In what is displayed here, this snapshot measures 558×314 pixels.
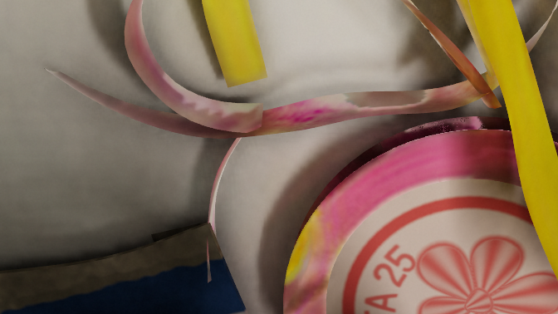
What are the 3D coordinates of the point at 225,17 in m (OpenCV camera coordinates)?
(-0.008, -0.021, 0.102)

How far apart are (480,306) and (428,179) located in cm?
2.6

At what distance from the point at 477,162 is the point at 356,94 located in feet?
0.074

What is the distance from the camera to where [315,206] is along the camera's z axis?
0.376ft

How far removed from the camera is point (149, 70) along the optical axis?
0.339 ft

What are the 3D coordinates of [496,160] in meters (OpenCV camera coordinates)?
(0.035, 0.000, 0.099)

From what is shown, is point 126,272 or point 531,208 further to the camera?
point 126,272

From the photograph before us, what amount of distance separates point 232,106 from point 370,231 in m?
0.031

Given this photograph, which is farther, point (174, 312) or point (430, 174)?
point (174, 312)

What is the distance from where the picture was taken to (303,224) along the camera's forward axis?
11.6 centimetres

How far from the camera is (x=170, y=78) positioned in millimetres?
107

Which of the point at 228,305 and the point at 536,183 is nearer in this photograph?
the point at 536,183

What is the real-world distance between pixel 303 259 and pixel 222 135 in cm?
2.6

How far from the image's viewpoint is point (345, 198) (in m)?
0.105

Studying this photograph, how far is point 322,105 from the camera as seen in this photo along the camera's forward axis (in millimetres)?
102

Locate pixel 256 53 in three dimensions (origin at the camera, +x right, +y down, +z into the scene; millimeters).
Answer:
(-3, -17, 105)

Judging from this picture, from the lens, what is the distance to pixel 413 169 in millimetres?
102

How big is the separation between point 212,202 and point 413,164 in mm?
36

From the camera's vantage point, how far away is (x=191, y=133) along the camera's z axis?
0.346 ft

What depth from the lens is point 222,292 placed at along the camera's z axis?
0.387 feet
